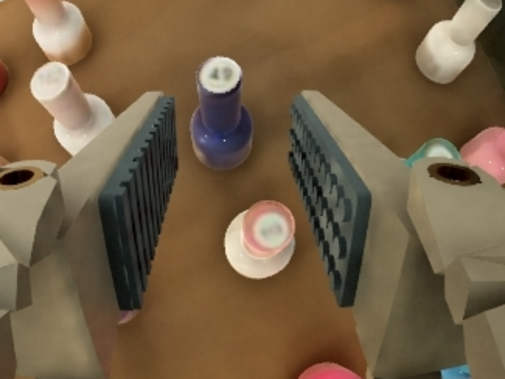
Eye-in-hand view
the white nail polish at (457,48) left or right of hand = Right.
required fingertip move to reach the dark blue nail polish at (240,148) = Right 0 cm, down 3 cm, forward 8 cm.
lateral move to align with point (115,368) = Left 6 cm.
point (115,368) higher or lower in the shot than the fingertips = Lower.
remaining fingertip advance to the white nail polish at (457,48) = 11 cm.
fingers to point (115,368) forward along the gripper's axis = 3 cm.
